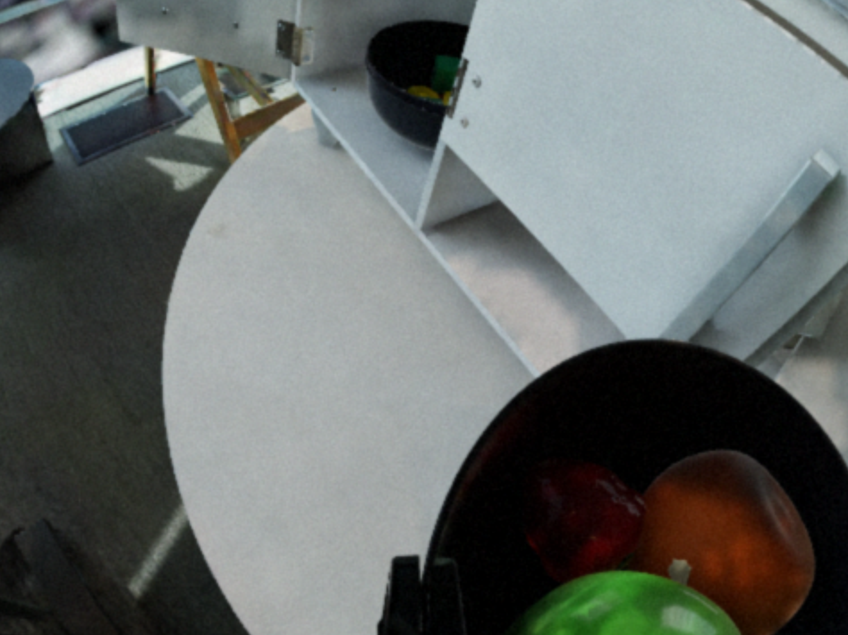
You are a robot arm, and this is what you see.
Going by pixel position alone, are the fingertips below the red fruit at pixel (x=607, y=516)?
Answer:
Yes.
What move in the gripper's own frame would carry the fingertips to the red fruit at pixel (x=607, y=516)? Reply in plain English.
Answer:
Shift 0.056 m right, 0.010 m down and 0.033 m forward.
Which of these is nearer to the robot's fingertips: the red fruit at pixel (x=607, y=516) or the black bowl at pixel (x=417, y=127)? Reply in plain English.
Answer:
closer: the red fruit
